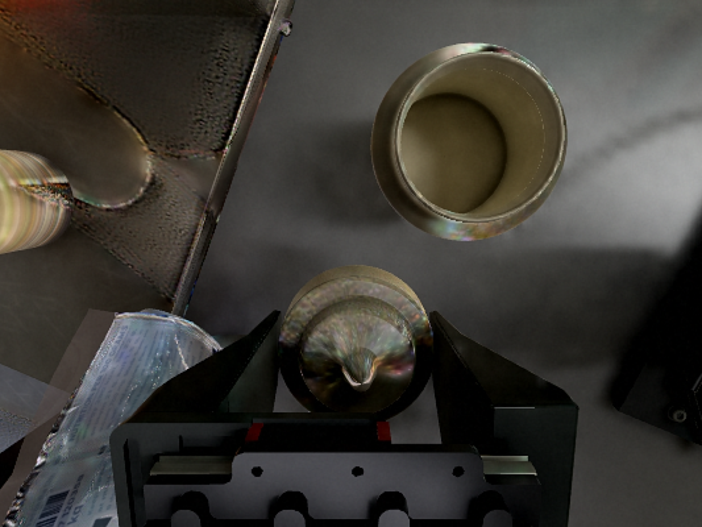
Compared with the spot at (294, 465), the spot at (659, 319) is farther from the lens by two hundred seventy-four millimetres.
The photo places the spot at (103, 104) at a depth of three hundred sixty-nine millimetres.
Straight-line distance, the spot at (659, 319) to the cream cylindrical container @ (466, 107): two hundred thirty-three millimetres.
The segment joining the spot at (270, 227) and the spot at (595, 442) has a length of three hundred six millimetres.
